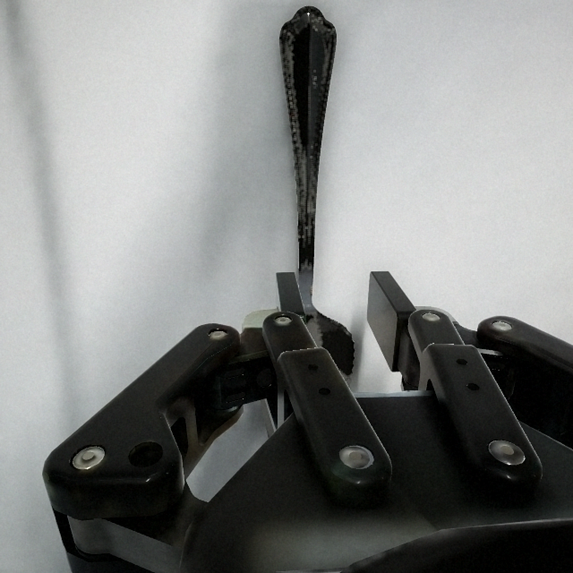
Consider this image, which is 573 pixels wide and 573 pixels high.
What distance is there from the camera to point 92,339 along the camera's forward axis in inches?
8.16

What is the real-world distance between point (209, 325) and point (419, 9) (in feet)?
0.45

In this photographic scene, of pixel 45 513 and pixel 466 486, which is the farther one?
pixel 45 513

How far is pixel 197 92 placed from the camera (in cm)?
17.1

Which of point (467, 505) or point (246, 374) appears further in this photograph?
point (246, 374)

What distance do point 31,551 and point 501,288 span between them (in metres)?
0.29

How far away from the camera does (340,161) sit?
0.18 metres

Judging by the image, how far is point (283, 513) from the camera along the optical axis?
74 millimetres

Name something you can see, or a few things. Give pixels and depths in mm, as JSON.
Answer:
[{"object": "metal cake server", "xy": [307, 27], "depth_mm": 161}]

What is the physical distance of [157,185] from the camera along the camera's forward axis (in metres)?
0.18

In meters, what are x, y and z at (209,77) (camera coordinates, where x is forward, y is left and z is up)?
(0.169, 0.029, 0.077)

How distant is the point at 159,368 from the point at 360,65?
13.4cm

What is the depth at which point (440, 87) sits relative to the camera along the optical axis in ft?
0.58

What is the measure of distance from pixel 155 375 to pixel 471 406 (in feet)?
0.22

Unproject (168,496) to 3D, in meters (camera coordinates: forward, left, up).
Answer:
(0.081, 0.021, -0.037)

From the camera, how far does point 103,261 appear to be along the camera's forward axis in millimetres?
193

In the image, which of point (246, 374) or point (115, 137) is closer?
point (246, 374)

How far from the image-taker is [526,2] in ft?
0.55
